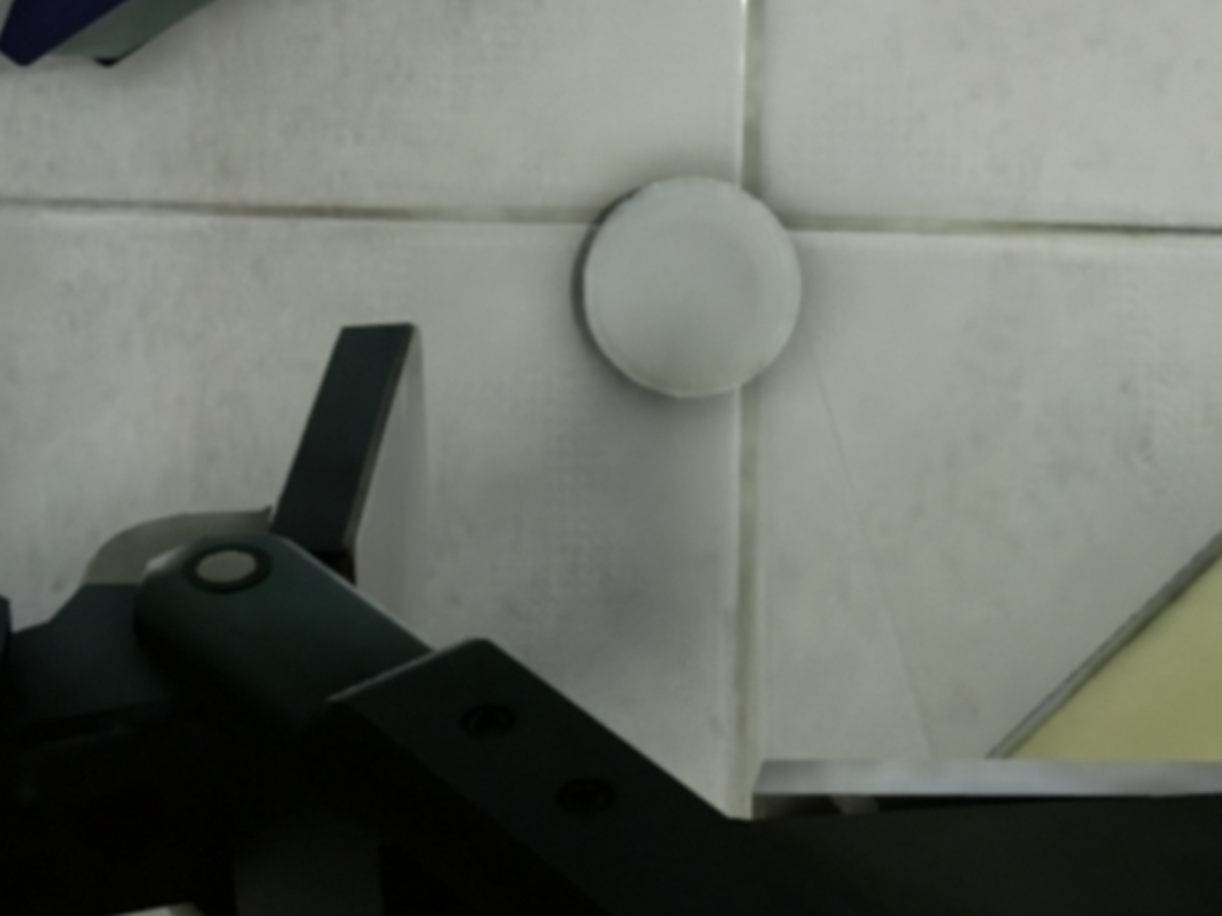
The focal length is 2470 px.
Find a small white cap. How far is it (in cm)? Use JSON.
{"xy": [651, 278], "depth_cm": 33.3}
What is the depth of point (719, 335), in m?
0.333
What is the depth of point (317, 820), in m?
0.144
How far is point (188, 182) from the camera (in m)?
0.334
